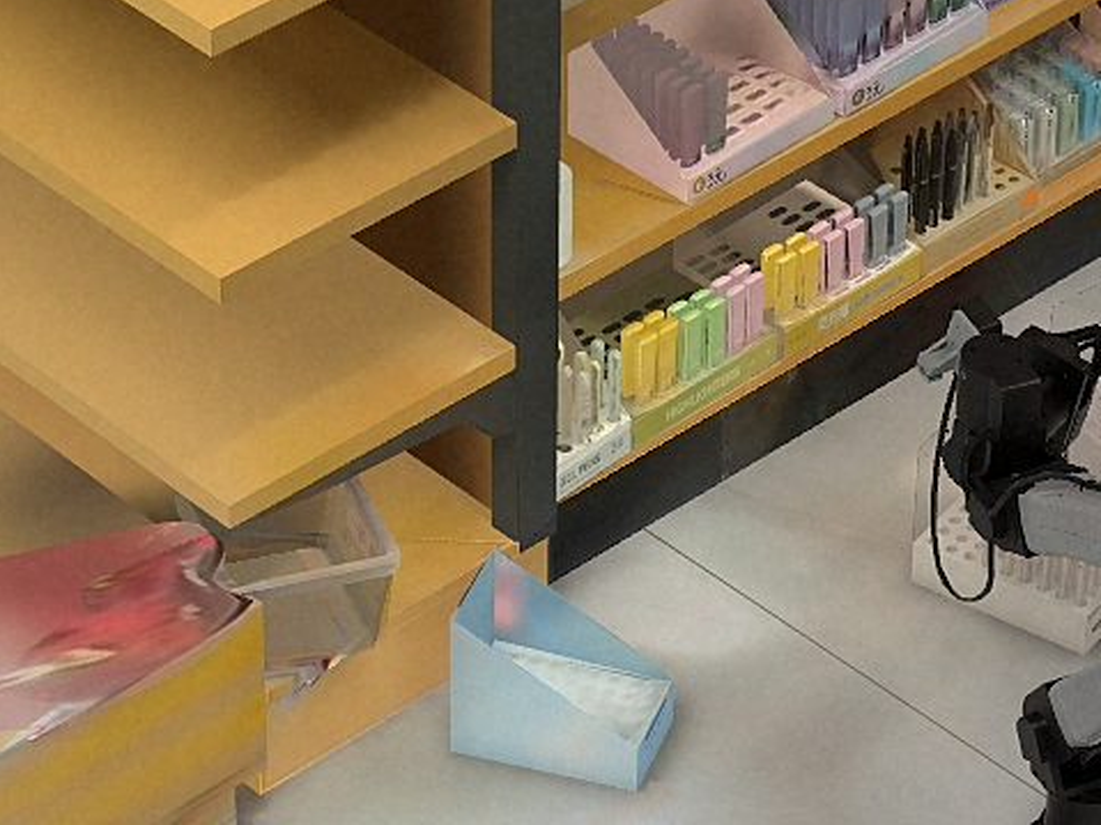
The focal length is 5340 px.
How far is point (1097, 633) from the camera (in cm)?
447.3
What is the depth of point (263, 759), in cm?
427.3
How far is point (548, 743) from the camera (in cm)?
434.1
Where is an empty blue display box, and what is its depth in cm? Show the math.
Pixel: (557, 683)
Edge pixels: (450, 635), (652, 761)
Span in pixels = √((652 − 450)² + (761 − 635)²) = 238 px
Actual span ≈ 20.0 cm
Depth = focal length × actual span / span in pixels = 5340 × 20.0 / 238 = 448.7 cm
